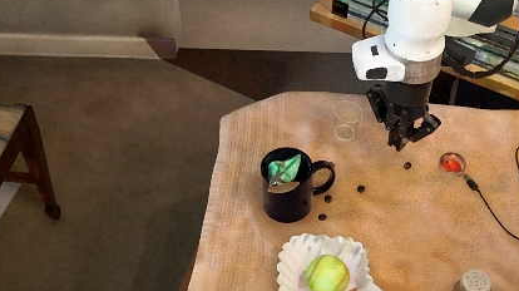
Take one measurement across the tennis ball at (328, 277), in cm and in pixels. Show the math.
Physical size ≈ 6.3 cm
Edges: (306, 277), (349, 277)
Size in pixels = 349 − 306 = 43 px
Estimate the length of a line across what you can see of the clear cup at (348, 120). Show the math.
Physical size ≈ 6.9 cm
Edges: (348, 101), (348, 140)
Size in pixels = 140 − 101 = 39 px
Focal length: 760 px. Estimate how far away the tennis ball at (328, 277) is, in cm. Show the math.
Depth = focal length × physical size / size in pixels = 760 × 6.3 / 43 = 111.3 cm
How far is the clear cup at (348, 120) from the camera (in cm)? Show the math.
Depth = focal length × physical size / size in pixels = 760 × 6.9 / 39 = 134.5 cm
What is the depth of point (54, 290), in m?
1.989
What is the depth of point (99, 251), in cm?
208.0
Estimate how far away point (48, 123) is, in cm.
239.9
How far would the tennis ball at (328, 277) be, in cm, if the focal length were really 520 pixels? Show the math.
Depth = focal length × physical size / size in pixels = 520 × 6.3 / 43 = 76.2 cm
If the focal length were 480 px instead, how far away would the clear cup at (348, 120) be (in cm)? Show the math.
Depth = focal length × physical size / size in pixels = 480 × 6.9 / 39 = 84.9 cm
